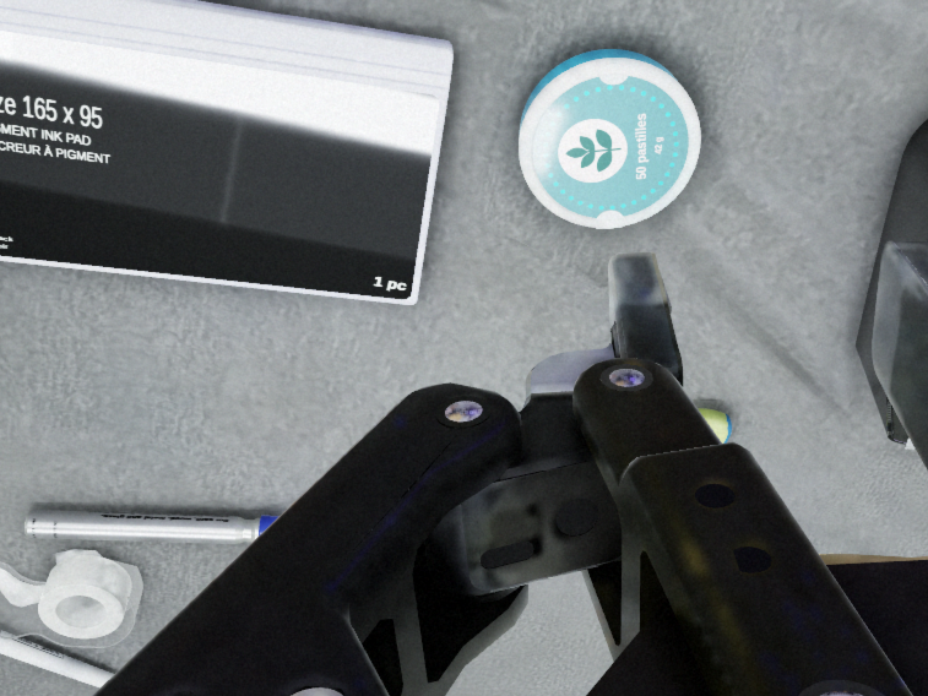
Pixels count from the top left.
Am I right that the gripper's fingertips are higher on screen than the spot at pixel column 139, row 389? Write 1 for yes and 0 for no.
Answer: 1
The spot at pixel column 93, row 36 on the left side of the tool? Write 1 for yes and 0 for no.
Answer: 1
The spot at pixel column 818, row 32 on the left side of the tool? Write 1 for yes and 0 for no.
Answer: 0
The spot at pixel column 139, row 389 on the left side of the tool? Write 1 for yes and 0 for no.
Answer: 1
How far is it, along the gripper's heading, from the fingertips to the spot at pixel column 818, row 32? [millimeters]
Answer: 319 mm
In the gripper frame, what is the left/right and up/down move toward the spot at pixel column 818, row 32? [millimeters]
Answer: right by 78 mm, down by 24 mm
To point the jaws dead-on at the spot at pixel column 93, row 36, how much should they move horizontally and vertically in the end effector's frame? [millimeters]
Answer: left by 207 mm, down by 15 mm
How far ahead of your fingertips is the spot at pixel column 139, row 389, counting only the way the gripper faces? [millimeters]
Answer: 316 mm
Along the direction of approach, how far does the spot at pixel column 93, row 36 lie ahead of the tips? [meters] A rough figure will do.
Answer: 0.27 m
